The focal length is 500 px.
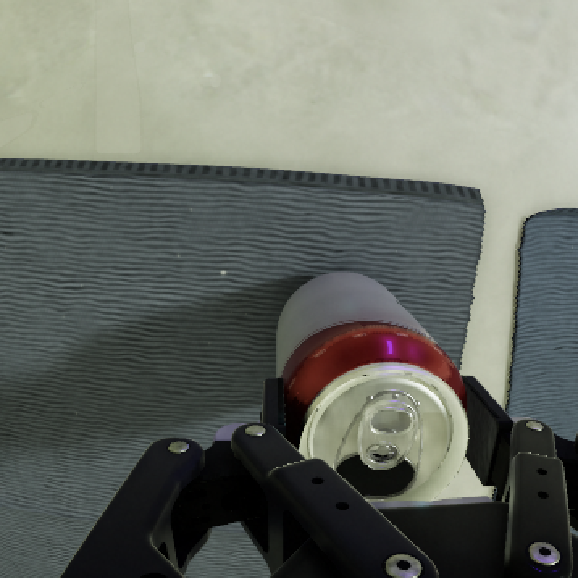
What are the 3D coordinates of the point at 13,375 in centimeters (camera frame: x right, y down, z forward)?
(-16.0, 4.4, 25.6)

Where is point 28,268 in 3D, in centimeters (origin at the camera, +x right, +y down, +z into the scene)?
(-13.9, -1.6, 24.4)

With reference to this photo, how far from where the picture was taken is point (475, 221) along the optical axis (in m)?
0.249

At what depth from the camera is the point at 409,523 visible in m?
0.085

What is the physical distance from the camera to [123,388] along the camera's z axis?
260 millimetres

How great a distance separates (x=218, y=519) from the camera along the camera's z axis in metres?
0.110

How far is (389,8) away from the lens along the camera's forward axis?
22.6 cm

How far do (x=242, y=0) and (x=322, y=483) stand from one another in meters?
0.229

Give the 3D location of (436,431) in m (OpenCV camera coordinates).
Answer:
(0.045, 0.042, 0.140)

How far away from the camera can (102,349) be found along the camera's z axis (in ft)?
0.837

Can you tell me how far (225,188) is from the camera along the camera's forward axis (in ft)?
0.791

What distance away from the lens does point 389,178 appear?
243 mm

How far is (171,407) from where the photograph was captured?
0.860 feet
